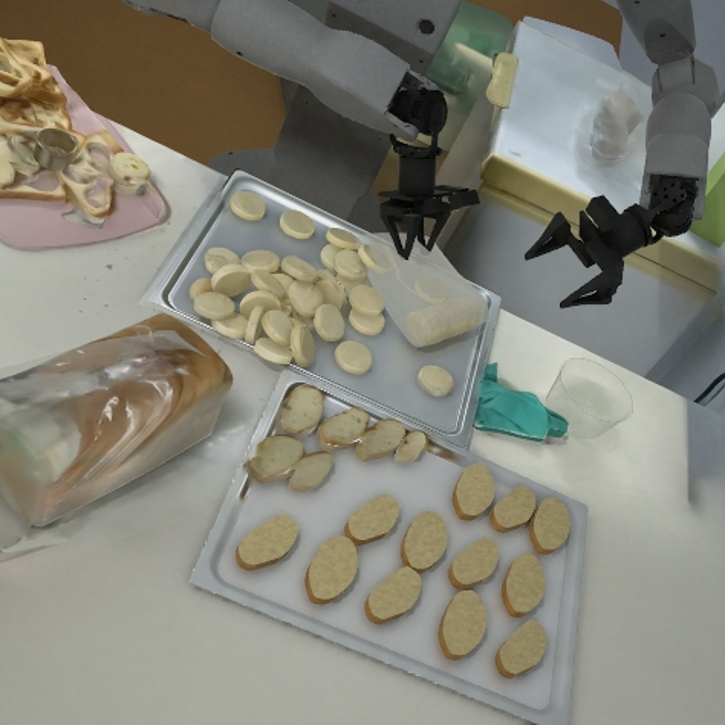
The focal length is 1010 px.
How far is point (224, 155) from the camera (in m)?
2.241
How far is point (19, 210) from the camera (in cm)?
133.1
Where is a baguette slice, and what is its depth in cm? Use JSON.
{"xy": [283, 448], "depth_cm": 124.8}
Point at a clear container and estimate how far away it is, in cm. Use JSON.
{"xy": [591, 387], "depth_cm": 157.7}
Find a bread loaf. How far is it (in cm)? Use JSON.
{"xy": [135, 383], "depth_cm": 107.7}
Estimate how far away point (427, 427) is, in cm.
138.6
